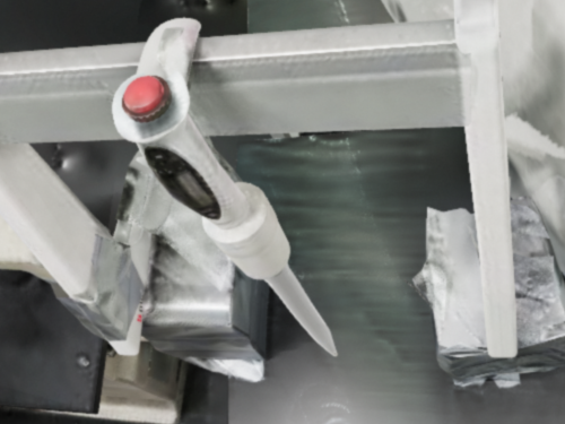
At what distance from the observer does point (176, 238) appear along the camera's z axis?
2.267 feet

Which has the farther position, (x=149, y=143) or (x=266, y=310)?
(x=266, y=310)

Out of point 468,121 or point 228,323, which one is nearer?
point 468,121

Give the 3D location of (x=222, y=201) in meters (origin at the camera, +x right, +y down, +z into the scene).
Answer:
(-0.030, -0.005, 0.467)

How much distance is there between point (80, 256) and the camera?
1.940 feet

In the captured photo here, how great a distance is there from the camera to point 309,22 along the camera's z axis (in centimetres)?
86.5

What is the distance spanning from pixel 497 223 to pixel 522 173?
163 millimetres

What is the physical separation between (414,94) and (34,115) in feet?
0.628

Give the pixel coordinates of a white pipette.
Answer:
(154, 93)

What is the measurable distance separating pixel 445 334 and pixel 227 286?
6.20 inches

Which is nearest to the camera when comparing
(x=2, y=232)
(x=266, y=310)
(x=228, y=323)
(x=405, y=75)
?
(x=405, y=75)

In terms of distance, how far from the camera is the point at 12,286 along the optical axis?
0.817 m

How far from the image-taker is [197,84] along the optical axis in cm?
43.3

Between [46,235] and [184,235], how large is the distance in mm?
154

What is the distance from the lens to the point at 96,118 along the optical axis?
0.466 m

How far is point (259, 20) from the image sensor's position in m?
0.879

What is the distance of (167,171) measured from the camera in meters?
0.429

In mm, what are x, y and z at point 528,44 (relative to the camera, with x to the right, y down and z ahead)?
(124, -84, 477)
